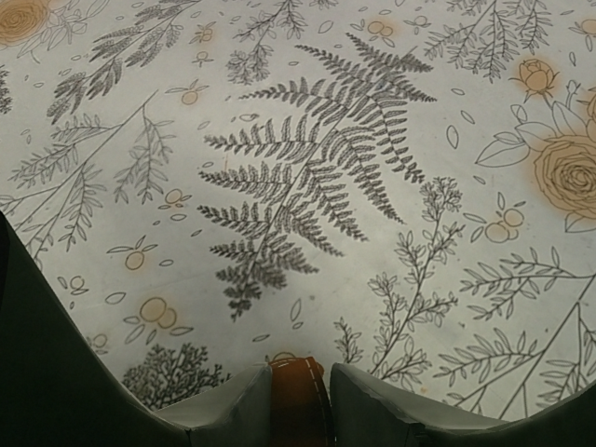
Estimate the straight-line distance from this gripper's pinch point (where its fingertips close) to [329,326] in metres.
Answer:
0.047

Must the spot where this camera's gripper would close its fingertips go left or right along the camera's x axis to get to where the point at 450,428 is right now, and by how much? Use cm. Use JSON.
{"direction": "right", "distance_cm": 1.7}

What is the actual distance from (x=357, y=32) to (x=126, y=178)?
0.470 feet

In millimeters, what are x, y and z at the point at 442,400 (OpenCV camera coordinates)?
(54, 67, 149)

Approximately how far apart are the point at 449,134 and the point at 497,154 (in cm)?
2.3

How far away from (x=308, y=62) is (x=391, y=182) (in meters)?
0.080

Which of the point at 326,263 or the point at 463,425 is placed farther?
the point at 326,263

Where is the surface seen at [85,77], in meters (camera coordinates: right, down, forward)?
(-0.116, -0.079, 0.211)

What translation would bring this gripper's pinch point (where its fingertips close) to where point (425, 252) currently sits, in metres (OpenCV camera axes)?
(0.053, -0.026, 0.054)

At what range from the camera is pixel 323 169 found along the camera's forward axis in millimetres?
185

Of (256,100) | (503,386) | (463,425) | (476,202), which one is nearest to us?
(463,425)

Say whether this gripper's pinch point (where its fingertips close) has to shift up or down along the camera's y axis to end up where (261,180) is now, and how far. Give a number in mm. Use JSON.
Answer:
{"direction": "up", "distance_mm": 59}

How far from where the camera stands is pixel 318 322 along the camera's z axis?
16.1cm

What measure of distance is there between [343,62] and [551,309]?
149 mm

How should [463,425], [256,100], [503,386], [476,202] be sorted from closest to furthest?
[463,425], [503,386], [476,202], [256,100]

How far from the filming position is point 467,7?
8.50 inches

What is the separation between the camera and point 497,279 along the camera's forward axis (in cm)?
16.4

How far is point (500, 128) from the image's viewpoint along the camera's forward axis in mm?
189

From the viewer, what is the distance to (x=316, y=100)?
0.199 metres

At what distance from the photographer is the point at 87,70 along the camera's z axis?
213mm

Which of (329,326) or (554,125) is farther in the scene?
(554,125)

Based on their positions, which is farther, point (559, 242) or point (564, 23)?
point (564, 23)

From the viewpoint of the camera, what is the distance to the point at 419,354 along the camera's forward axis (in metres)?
0.155

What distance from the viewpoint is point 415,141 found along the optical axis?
18.9 centimetres

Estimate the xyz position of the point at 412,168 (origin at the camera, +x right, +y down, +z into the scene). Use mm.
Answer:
(53, -26, 184)

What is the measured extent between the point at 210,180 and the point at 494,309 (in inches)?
5.30
